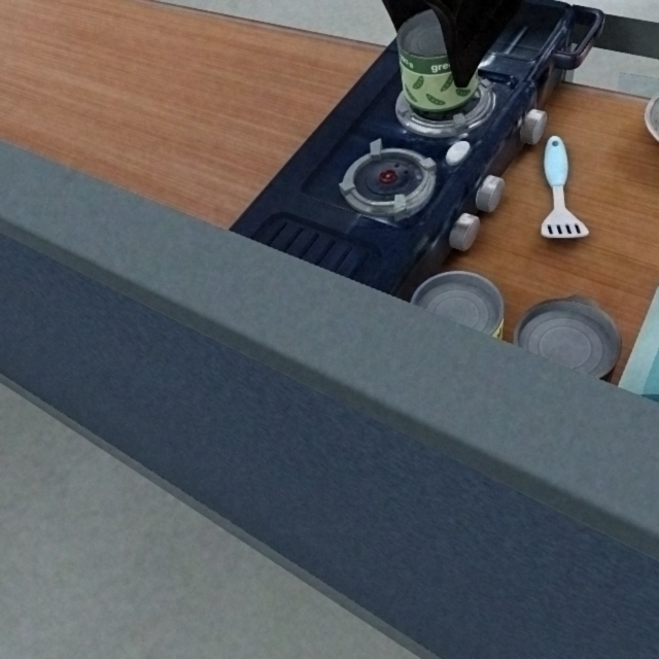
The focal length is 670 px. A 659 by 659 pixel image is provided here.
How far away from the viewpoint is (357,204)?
54.3 cm

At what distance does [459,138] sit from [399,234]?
0.118m

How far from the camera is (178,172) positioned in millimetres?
676

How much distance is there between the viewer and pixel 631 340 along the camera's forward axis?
1.583 feet

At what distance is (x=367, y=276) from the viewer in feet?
1.657

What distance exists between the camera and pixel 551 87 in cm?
62.9

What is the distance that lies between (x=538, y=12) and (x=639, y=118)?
0.154m

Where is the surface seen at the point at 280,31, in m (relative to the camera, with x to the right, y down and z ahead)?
(-0.057, -0.348, 0.786)

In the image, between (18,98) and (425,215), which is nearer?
(425,215)

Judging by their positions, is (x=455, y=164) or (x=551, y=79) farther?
(x=551, y=79)

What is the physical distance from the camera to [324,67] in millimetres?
731

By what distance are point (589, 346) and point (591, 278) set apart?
0.416ft

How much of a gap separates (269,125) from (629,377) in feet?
1.580

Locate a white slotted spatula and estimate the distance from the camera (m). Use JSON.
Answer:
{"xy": [555, 154], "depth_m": 0.580}

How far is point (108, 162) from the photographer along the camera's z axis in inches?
27.78

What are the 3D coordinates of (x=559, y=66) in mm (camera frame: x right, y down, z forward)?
(210, -240, 614)

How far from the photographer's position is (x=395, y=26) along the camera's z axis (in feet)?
1.800

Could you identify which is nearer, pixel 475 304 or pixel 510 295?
pixel 475 304
